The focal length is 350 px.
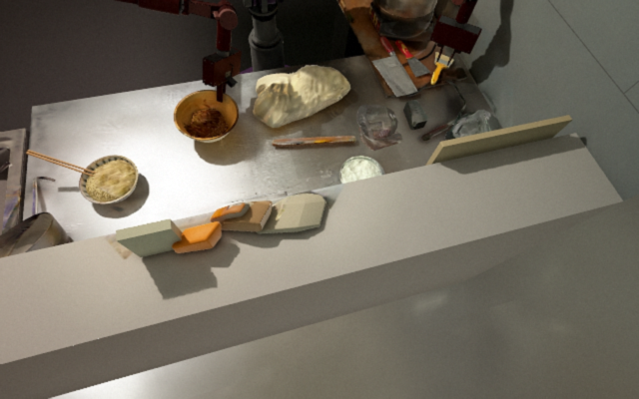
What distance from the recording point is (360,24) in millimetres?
1587

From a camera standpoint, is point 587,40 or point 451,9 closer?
point 587,40

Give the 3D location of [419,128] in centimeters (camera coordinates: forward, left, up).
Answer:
(136.7, -39.0, 27.8)

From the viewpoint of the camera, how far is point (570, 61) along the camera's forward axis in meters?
1.06

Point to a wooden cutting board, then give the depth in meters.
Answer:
[366, 30], 1.572 meters

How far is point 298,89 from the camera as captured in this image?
128.3 centimetres

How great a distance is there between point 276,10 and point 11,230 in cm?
123.1

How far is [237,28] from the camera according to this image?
2678mm

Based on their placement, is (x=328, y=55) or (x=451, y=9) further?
(x=328, y=55)

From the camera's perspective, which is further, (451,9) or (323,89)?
(451,9)

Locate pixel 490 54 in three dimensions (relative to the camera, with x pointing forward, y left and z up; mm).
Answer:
(1370, -668, 567)

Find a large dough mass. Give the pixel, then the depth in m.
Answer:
(314, 85), 1.299 m

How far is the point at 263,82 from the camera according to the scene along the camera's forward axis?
134.7cm

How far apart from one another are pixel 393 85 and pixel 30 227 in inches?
53.14

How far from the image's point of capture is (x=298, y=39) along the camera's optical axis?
8.743 feet

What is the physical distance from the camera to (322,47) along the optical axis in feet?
8.67

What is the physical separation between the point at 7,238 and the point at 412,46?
163.3cm

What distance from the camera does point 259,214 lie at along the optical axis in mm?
849

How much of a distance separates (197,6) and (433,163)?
82.0 centimetres
